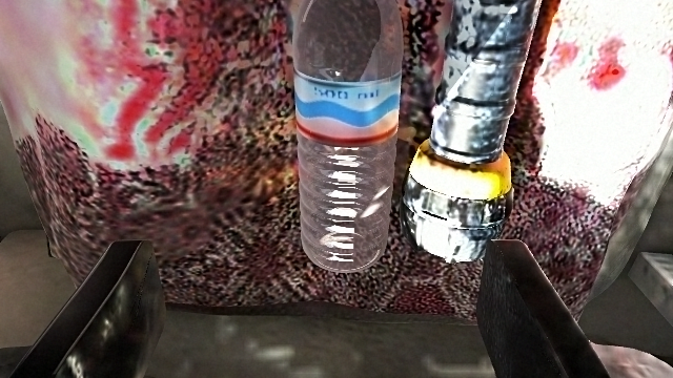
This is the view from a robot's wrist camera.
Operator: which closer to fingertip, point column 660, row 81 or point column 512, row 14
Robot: Nearer: point column 512, row 14
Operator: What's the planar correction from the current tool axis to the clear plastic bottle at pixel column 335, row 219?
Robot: It's 0.003 metres right and 0.085 metres down.
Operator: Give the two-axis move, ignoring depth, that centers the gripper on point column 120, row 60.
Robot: That's 0.095 metres left and 0.016 metres up.
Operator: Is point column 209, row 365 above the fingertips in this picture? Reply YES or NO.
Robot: NO.
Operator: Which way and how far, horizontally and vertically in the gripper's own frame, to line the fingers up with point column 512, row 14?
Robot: Go 0.087 metres right and 0.033 metres up.
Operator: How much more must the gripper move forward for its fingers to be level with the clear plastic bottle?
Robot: 0.161 metres forward.
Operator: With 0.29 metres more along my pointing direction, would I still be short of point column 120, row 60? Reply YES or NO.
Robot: NO
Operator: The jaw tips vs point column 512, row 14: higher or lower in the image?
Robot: The jaw tips are lower in the image.
